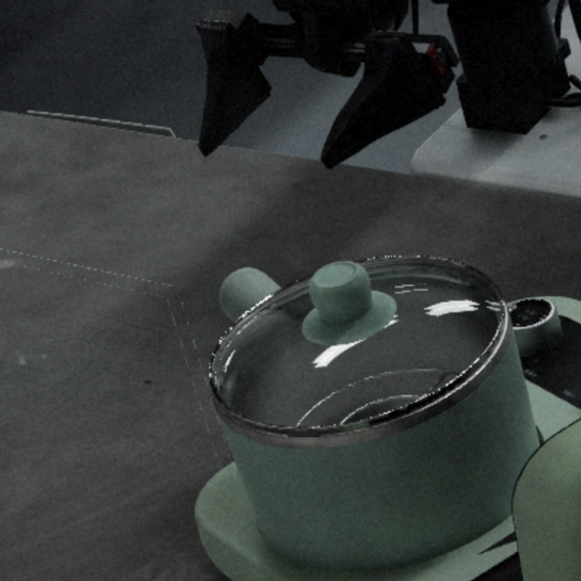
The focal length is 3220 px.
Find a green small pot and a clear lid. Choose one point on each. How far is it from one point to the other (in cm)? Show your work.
Green small pot: pixel (423, 466), depth ≈ 159.8 cm
Clear lid: pixel (344, 314), depth ≈ 162.1 cm
Offset across the image ≈ 8.5 cm
Depth offset = 162.1 - 159.8 = 2.3 cm
Straight-line distance = √(offset across the image² + depth offset²) = √(8.5² + 2.3²) = 8.8 cm
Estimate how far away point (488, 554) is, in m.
1.614
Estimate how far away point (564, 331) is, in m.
1.762
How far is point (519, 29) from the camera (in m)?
2.037
